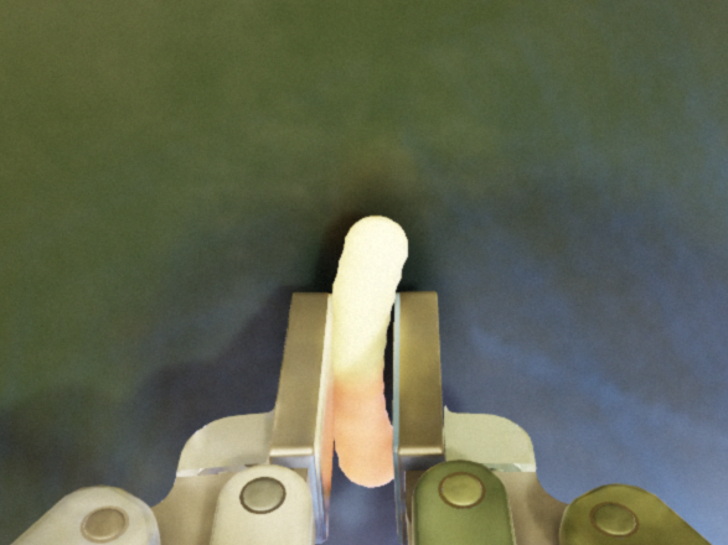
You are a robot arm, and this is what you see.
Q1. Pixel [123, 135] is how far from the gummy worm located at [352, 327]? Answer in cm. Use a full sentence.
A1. Pixel [123, 135] lies at a distance from the gummy worm located at [352, 327] of about 5 cm.

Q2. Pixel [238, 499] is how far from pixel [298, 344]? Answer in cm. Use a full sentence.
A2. Pixel [238, 499] lies at a distance from pixel [298, 344] of about 3 cm.

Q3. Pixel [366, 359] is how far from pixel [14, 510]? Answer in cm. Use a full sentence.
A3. Pixel [366, 359] lies at a distance from pixel [14, 510] of about 9 cm.

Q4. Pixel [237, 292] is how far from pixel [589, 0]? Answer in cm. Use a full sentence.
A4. Pixel [237, 292] lies at a distance from pixel [589, 0] of about 7 cm.

